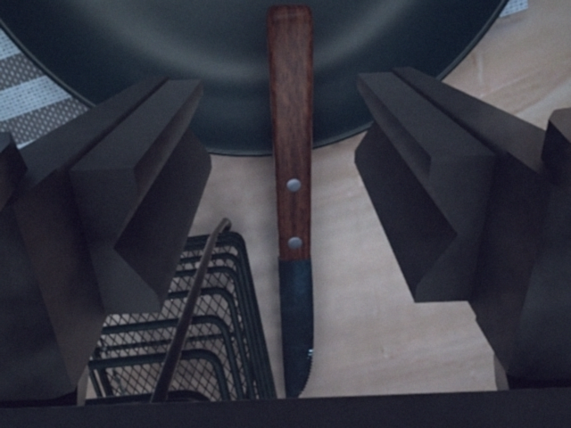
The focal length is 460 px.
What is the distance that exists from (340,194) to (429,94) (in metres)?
0.139

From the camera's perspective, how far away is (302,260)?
0.202m

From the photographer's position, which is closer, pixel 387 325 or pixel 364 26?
pixel 364 26

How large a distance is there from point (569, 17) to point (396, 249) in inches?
7.02

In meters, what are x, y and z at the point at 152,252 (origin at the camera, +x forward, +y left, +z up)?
(0.066, 0.019, -0.006)

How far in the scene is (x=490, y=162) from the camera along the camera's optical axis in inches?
2.12

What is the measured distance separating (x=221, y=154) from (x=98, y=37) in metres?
0.065

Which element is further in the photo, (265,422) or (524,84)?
(524,84)

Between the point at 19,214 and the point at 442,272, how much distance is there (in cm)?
5.0

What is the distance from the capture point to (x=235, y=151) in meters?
0.181

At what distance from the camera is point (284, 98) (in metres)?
0.157

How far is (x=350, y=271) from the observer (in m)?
0.230

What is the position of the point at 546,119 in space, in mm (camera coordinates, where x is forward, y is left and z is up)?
(205, -116, 42)

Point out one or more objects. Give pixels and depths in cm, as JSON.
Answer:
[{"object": "black wire utensil holder", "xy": [220, 235], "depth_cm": 18.8}, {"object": "knife", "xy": [297, 363], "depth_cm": 23.7}]

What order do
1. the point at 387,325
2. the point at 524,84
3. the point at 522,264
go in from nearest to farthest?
the point at 522,264 → the point at 524,84 → the point at 387,325

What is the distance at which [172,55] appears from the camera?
7.22 inches

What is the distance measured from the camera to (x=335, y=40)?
0.183 m

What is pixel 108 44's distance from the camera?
17.9cm
